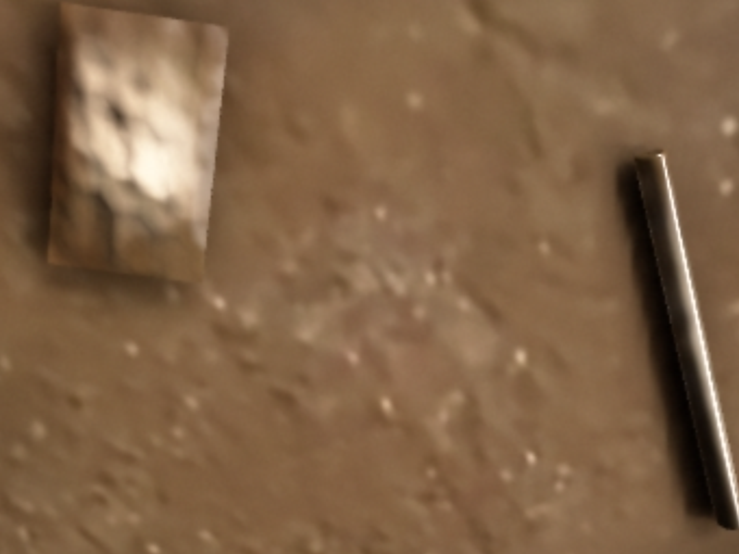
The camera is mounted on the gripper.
Seen from the camera, the surface at (120, 266) lies at a depth of 12.4 centimeters.
The surface at (681, 331) lies at roughly 14.6 centimeters from the camera.
The surface at (707, 387) lies at roughly 15.0 centimeters from the camera.
The range from the camera to the surface at (216, 146) is 12.2 centimeters.
From the viewpoint of this photo, the surface at (101, 140) is 11.6 centimeters away.
The depth of the surface at (107, 270) is 12.5 centimeters.
The estimated depth of the surface at (53, 242) from the camera is 12.3 centimeters.
